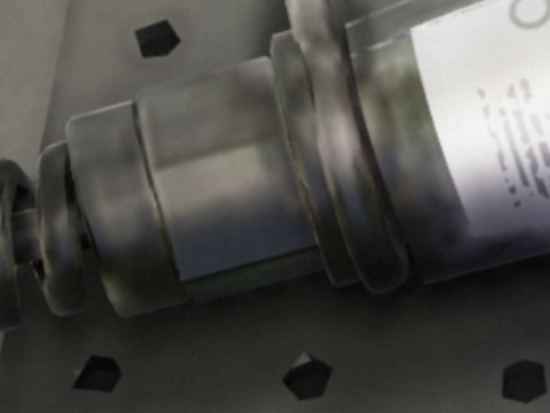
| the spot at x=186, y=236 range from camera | 59.6 cm. |
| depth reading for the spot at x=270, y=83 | 60.1 cm. |
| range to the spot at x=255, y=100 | 59.9 cm. |
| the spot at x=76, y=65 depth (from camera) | 64.6 cm. |
